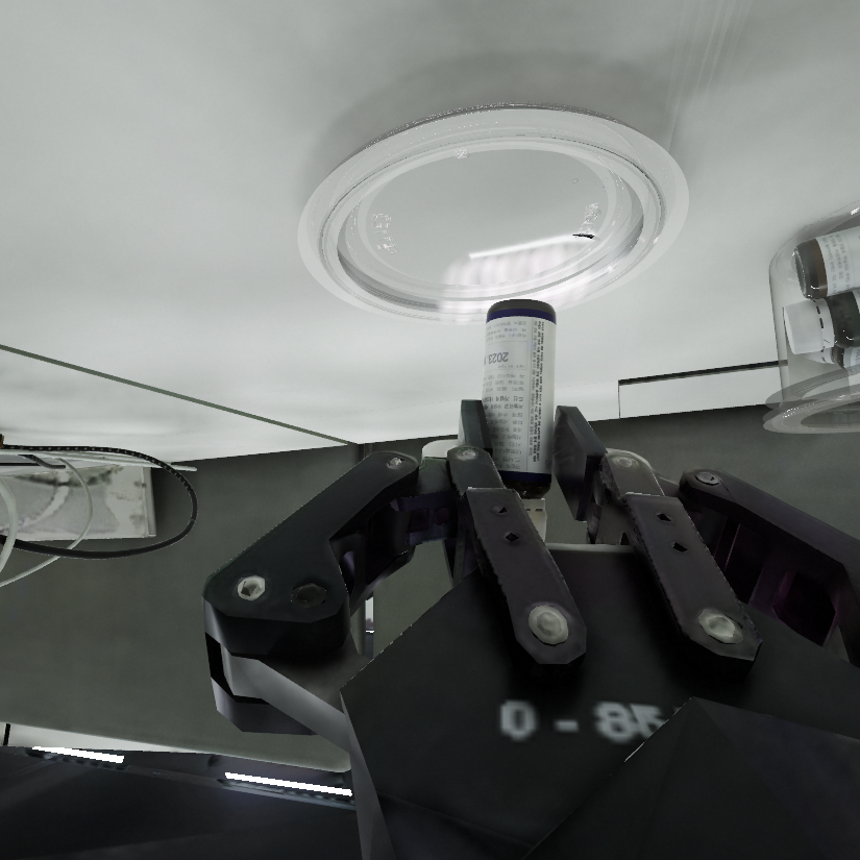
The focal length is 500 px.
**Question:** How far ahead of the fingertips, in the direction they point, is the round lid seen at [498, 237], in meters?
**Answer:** 0.044 m

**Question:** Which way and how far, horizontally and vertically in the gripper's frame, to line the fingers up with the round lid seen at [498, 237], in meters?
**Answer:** left 0.002 m and up 0.060 m

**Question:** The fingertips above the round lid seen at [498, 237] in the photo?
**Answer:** no

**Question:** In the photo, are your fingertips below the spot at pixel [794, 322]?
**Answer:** yes

